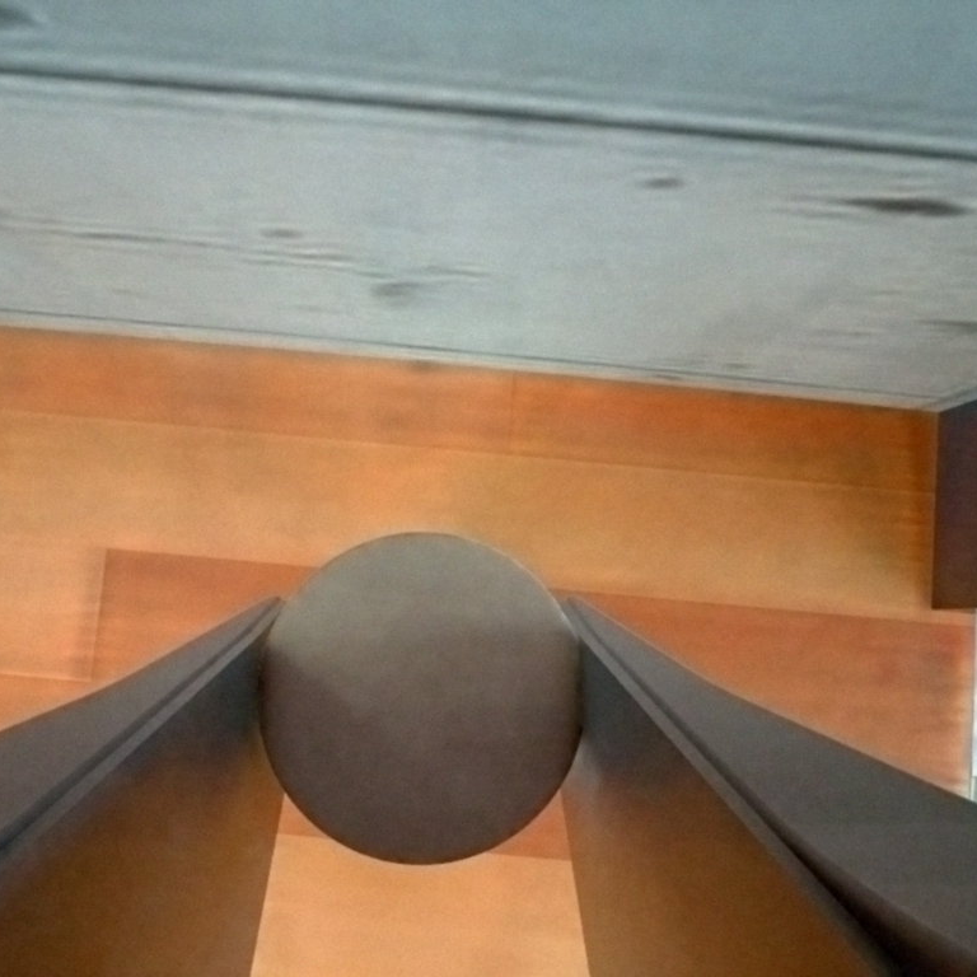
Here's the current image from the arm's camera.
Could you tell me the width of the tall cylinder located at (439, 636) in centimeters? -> about 2.9 centimetres
